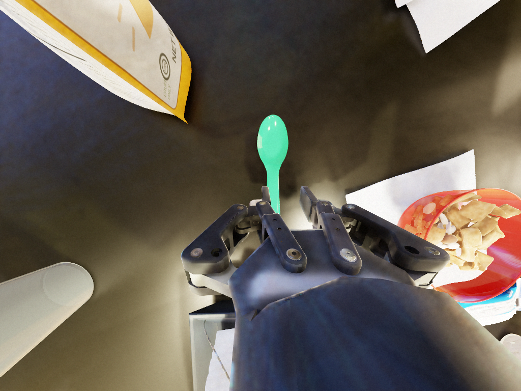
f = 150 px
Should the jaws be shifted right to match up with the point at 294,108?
yes

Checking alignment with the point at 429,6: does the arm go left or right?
right

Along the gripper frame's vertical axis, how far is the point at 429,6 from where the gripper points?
up by 18.2 cm

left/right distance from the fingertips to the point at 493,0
right by 22.3 cm

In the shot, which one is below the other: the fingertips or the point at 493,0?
the fingertips

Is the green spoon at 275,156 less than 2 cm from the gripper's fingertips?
no

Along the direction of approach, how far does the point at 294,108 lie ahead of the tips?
4.5 cm

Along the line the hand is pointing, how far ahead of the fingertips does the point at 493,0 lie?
8.0 cm

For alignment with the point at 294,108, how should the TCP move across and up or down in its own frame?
right by 1.3 cm, up by 8.6 cm

